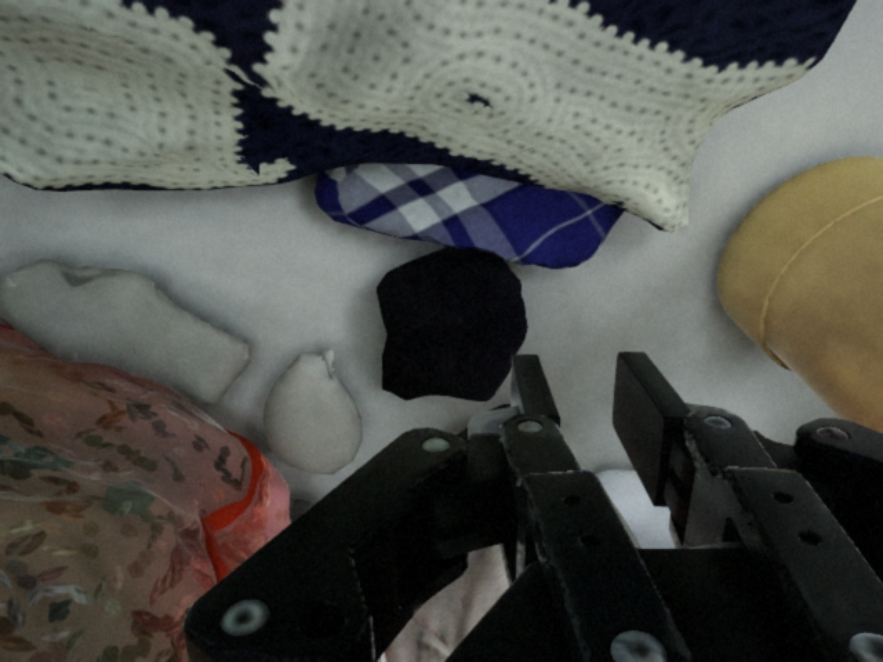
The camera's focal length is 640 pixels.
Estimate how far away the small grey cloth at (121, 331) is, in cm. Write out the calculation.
Real size ≈ 4.2 cm
Endpoints: (110, 365), (141, 274)
Size in pixels = √((141 − 110)² + (365 − 274)²) = 96 px
Distance = focal length × real size ÷ size in pixels = 640 × 4.2 ÷ 96 = 28.0 cm
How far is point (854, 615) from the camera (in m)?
0.073
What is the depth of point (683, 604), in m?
0.083
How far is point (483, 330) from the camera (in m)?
0.273
